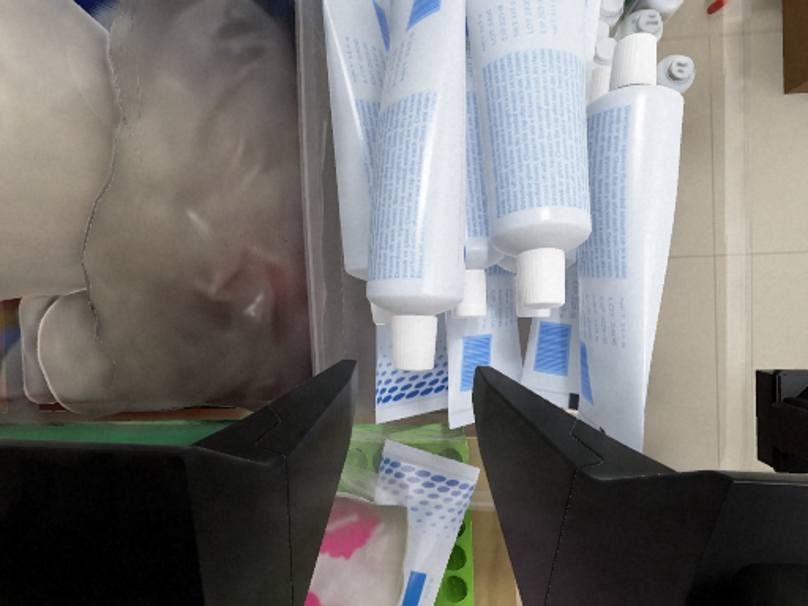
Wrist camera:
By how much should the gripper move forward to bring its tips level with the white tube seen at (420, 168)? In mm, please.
47 mm
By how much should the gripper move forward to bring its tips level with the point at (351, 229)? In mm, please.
81 mm
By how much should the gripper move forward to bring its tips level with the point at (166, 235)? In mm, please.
97 mm
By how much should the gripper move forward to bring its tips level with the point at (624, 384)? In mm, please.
41 mm
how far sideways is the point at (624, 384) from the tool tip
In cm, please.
8.2 cm right
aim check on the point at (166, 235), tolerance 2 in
no
